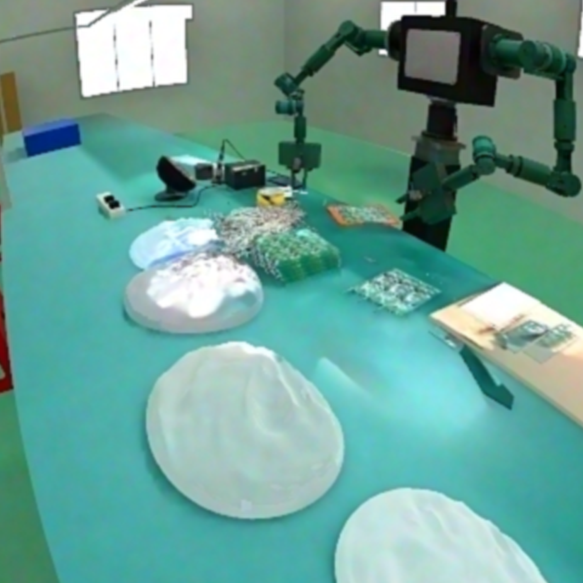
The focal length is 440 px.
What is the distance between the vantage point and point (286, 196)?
1.66 meters

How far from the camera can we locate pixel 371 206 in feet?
5.24

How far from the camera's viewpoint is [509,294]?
106.5cm

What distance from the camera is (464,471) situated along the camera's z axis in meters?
0.61

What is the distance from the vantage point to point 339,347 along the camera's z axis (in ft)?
2.88

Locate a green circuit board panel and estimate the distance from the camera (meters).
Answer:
[301, 252], 1.106 meters

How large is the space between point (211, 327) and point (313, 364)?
230mm

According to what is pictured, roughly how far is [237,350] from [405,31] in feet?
4.17

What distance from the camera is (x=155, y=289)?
959 millimetres

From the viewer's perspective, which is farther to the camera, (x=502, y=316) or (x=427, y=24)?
(x=427, y=24)

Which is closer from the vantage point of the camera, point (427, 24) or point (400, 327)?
point (400, 327)

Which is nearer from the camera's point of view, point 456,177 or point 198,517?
point 198,517

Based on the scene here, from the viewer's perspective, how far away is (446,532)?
472mm

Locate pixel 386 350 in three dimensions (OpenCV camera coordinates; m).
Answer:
(0.192, 0.118, 0.871)

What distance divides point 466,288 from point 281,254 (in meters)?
0.49

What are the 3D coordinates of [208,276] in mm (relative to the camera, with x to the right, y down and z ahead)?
(-190, -36, 1003)

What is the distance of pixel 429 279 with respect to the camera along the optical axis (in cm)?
114.0

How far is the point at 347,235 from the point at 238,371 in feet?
2.52
